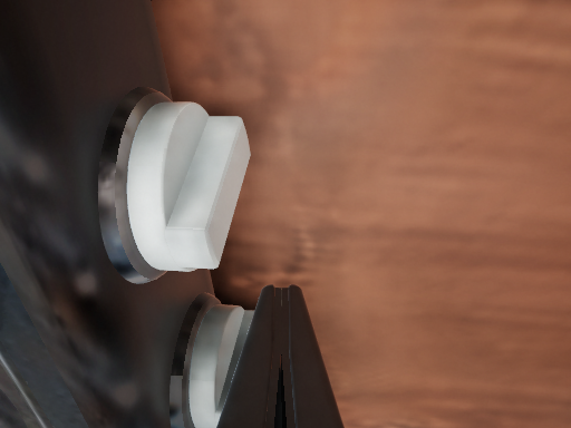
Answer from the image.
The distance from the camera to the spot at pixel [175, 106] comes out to 0.082 m.
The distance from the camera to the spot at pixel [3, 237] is 0.065 m.
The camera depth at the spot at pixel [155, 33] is 0.089 m.
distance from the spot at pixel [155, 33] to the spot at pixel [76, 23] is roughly 0.024 m
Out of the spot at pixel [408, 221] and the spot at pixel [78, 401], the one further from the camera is the spot at pixel [408, 221].
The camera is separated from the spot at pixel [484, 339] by 0.124 m.
